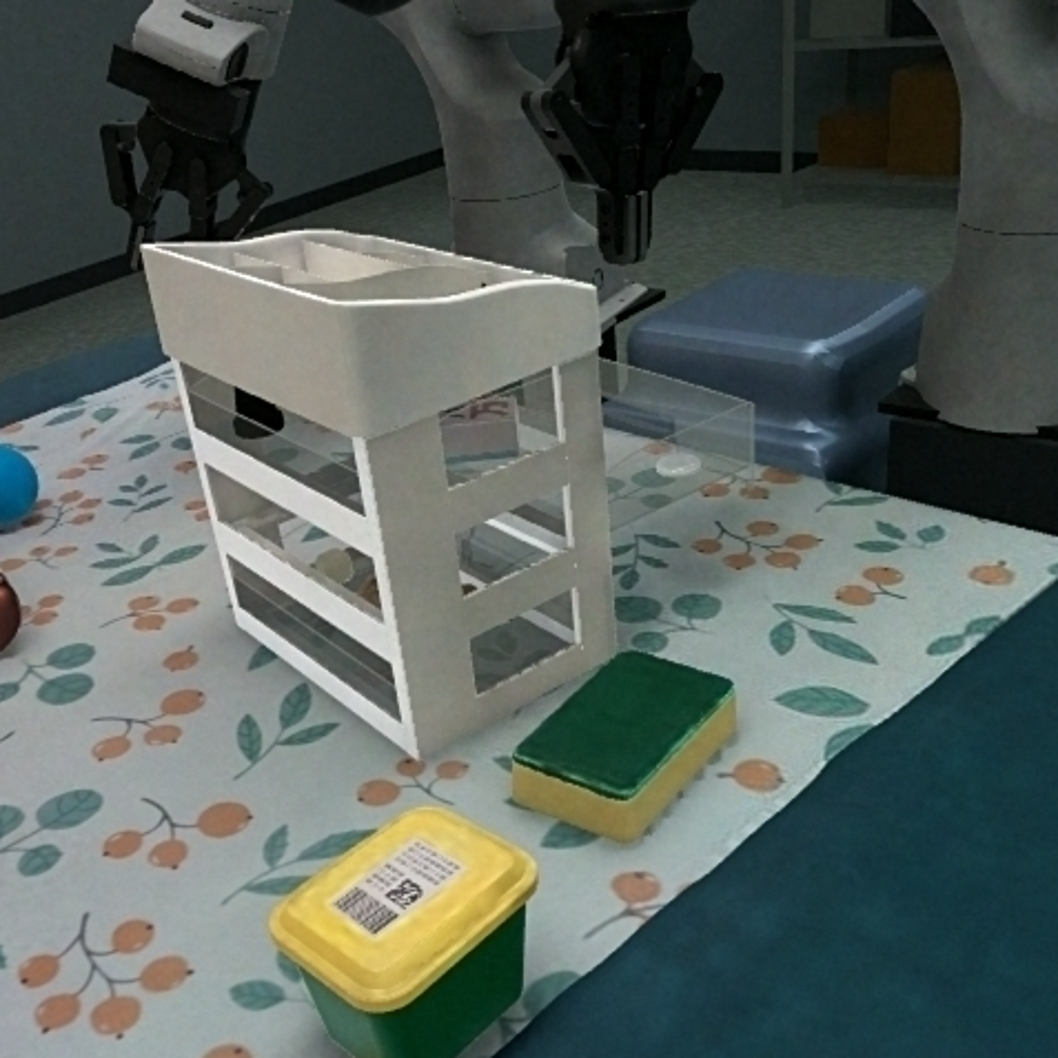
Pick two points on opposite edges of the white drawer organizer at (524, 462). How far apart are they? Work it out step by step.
Actual size ≈ 32.7 cm
Opposite edges: (139, 246), (614, 604)
Size in pixels = sqrt((614 - 139)^2 + (604 - 246)^2) = 595 px
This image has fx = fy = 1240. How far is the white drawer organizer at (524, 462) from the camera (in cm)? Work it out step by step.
Depth = focal length * actual size / size in pixels = 1240 * 32.7 / 595 = 68.1 cm
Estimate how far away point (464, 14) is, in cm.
109.8
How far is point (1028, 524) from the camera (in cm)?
93.7
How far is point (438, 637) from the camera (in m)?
0.642
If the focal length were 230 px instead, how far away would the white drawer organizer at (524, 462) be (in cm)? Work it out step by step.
Depth = focal length * actual size / size in pixels = 230 * 32.7 / 595 = 12.6 cm
